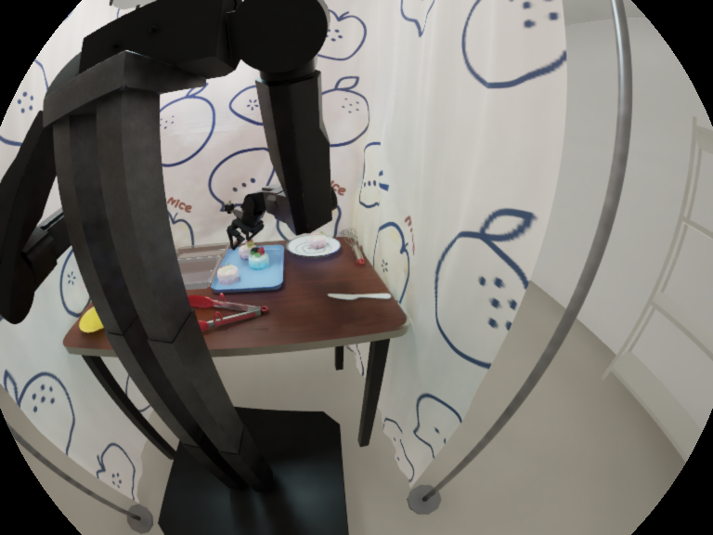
(1) I'm trying to figure out how much farther back the surface at (x=458, y=371) is than the surface at (x=472, y=214). Any idea?
Solution: 75 millimeters
(2) Which one's nearer, the surface at (x=247, y=529) or the surface at (x=345, y=127)?
Solution: the surface at (x=247, y=529)
(3) Q: distance between the surface at (x=458, y=371) and the white plate at (x=298, y=247)?
Solution: 721 millimeters
(4) Tell me which of the white plate at (x=298, y=247) and the surface at (x=410, y=208) is more distant from the lens.
Solution: the white plate at (x=298, y=247)
